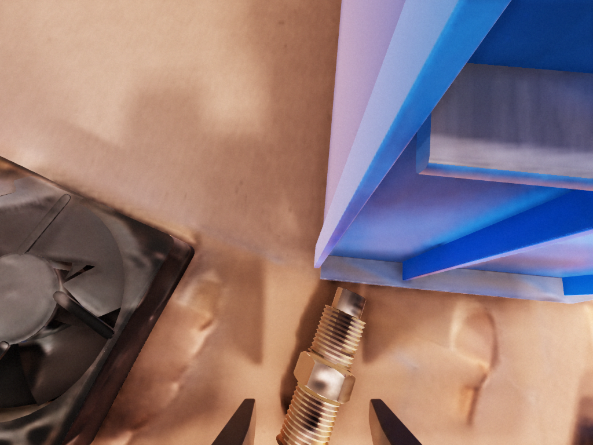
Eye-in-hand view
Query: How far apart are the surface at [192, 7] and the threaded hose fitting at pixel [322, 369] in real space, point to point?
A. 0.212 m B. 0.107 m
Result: A.
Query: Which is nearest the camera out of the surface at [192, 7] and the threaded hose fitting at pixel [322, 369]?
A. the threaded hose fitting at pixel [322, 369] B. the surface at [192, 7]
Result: A.
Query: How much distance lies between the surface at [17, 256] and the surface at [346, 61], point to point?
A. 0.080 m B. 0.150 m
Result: B.
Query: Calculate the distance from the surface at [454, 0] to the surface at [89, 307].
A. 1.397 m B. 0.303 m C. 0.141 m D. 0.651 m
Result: C.
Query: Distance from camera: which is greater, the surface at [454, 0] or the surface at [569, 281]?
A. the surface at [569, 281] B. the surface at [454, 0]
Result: A.
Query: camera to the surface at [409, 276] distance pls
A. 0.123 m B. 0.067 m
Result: A.
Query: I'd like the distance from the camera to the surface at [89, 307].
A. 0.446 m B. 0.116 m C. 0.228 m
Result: B.
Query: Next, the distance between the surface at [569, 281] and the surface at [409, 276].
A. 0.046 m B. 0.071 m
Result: B.
